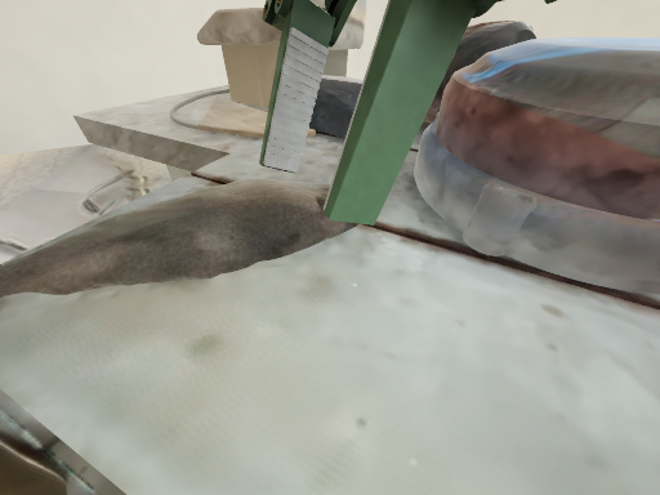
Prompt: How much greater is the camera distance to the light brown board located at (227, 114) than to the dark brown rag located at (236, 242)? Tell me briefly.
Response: Looks like 232mm.

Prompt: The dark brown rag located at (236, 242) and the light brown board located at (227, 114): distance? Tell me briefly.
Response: Straight line: 330mm.

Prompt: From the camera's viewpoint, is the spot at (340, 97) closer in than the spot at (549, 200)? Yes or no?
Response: no

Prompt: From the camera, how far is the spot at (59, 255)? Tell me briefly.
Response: Around 157mm.

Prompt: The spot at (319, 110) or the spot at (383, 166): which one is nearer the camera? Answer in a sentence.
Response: The spot at (383, 166) is nearer.

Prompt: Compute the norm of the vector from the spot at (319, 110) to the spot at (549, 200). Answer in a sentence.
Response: I get 294mm.

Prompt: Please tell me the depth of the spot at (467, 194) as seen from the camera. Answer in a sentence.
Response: It's 182mm away.

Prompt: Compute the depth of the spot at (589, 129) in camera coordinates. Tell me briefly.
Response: About 127mm from the camera.

